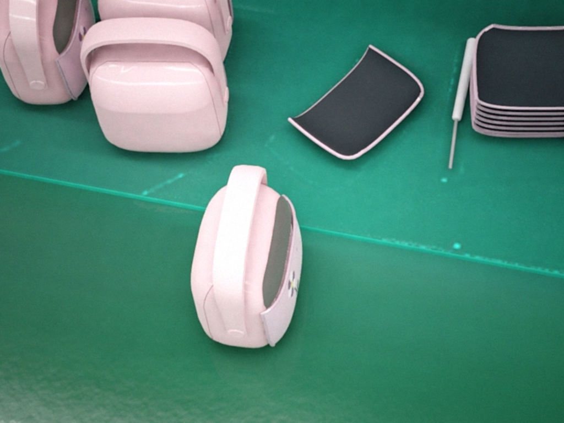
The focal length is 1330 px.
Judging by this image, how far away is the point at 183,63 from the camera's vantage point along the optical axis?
3.368 feet

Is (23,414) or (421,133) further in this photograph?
(421,133)

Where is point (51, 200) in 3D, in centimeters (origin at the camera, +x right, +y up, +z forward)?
(-18.9, 0.9, 109.3)

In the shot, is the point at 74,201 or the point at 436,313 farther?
the point at 74,201

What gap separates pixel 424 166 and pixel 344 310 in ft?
0.461

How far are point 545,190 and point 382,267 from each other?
14.4cm

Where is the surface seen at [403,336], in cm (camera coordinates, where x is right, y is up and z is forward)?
(9.2, -9.4, 100.8)

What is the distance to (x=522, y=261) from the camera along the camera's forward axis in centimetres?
102.4

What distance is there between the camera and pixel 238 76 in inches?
44.63

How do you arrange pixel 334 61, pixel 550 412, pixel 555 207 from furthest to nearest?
pixel 334 61 → pixel 555 207 → pixel 550 412

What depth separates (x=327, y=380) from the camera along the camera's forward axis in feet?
3.263

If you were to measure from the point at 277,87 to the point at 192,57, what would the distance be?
117 mm

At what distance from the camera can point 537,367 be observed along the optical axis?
98.6 cm

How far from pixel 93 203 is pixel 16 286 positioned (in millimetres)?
93

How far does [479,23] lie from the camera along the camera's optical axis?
3.746ft

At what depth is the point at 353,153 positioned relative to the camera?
1071 millimetres

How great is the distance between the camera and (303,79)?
1.127 m
